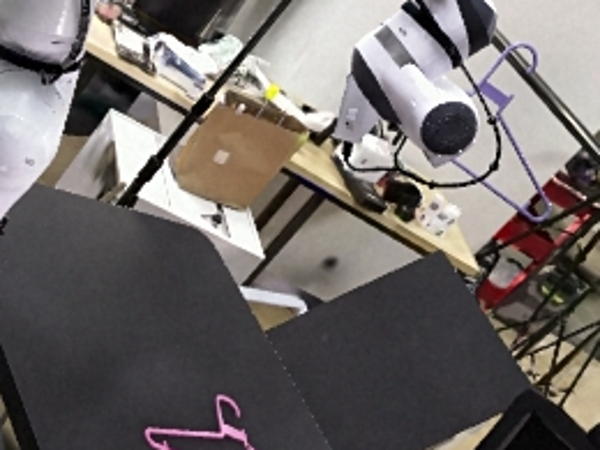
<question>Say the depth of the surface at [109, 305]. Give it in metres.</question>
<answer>1.98 m</answer>
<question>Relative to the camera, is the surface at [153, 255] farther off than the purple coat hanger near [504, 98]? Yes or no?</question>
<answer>yes</answer>
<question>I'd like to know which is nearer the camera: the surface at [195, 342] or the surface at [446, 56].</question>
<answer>the surface at [446, 56]</answer>
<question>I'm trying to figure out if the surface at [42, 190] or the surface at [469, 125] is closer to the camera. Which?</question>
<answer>the surface at [469, 125]</answer>
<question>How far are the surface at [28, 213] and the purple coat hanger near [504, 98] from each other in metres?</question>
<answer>0.86 m</answer>
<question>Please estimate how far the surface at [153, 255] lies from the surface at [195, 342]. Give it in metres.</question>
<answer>0.24 m</answer>
